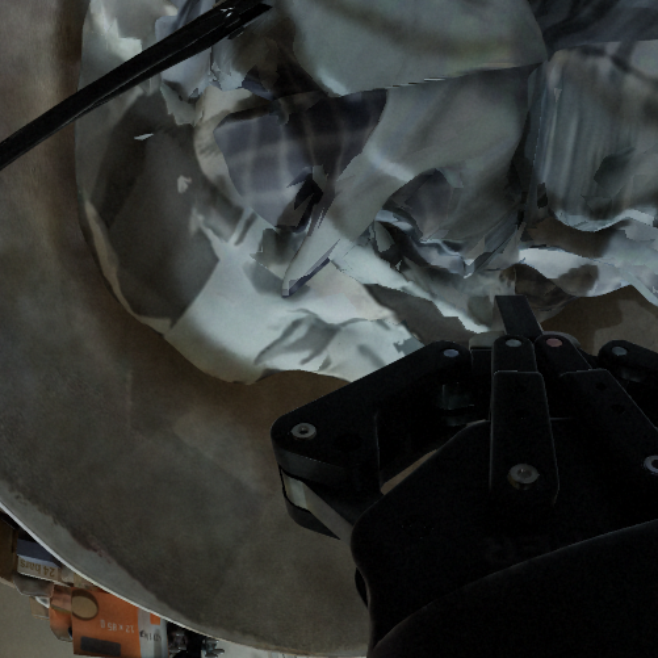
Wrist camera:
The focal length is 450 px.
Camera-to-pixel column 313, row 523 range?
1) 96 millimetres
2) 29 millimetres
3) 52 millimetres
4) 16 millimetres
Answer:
1
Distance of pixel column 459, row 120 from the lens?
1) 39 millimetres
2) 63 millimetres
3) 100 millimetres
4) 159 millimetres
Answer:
3
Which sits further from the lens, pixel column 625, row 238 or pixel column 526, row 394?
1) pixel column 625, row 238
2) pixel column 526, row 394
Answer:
1
